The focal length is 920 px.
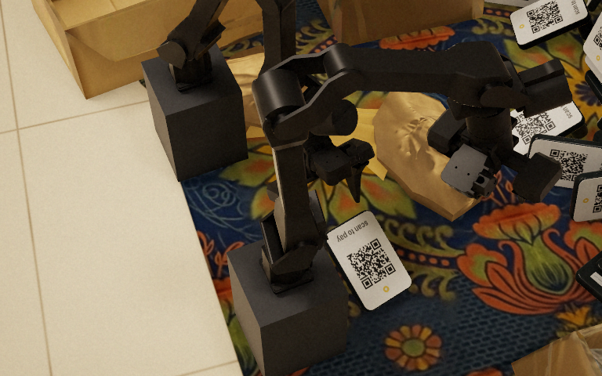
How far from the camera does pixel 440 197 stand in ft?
5.410

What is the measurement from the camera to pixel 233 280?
142.7 centimetres

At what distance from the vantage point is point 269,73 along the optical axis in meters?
1.074

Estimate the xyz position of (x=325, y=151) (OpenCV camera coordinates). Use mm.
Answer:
(40, -59, 1496)

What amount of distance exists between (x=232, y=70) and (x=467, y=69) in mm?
864

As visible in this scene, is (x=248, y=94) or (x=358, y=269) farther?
(x=248, y=94)

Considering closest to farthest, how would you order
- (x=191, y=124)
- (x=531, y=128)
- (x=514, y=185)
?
(x=514, y=185) → (x=191, y=124) → (x=531, y=128)

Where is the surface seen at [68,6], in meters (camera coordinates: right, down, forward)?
(-0.505, -0.394, 2.009)

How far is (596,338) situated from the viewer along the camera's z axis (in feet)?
4.439

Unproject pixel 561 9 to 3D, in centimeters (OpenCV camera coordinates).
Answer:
(53.1, -36.3, 188.3)

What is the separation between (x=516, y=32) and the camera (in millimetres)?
1914

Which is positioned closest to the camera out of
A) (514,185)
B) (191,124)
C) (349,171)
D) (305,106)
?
(305,106)

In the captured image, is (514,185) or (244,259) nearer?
(514,185)

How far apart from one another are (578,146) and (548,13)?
1.277 ft

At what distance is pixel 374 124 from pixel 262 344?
0.571 meters

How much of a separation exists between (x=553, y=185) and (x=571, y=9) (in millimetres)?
774

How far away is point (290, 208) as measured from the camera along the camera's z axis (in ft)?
4.000

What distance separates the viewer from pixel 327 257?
1.394m

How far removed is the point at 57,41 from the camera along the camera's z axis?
6.117ft

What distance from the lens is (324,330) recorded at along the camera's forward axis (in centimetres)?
141.4

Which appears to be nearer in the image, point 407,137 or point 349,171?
point 349,171

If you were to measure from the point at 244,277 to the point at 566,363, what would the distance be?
479mm

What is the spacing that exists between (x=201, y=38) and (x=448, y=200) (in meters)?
0.525
